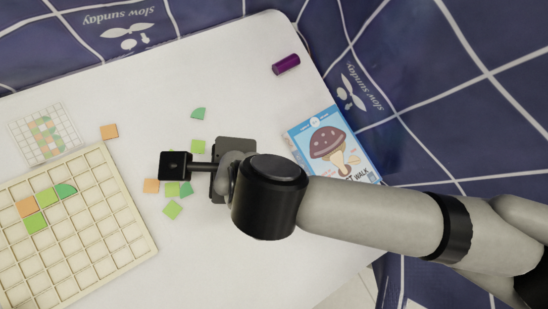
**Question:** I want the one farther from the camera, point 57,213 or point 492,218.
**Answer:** Point 57,213 lies farther out.

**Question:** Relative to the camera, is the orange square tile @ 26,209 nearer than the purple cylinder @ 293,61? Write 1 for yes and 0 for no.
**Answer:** 1

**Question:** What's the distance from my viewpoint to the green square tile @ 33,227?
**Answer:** 0.400 m from the camera.

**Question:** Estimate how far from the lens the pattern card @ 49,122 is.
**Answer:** It's about 0.436 m away.

